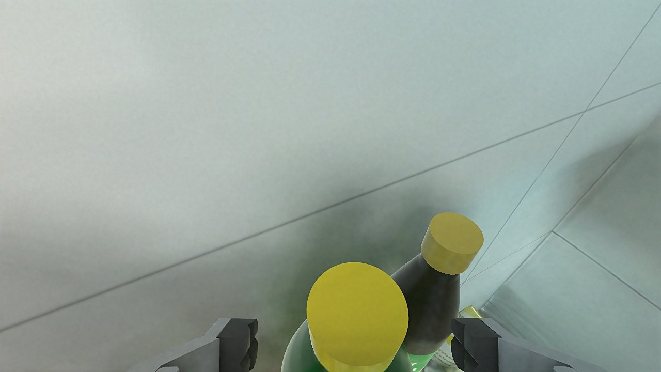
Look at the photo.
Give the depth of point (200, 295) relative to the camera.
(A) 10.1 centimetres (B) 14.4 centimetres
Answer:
(B)
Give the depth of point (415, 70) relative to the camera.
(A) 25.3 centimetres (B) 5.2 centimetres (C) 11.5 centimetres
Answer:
(C)
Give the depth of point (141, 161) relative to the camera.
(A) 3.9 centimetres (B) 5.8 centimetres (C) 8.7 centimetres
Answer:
(C)
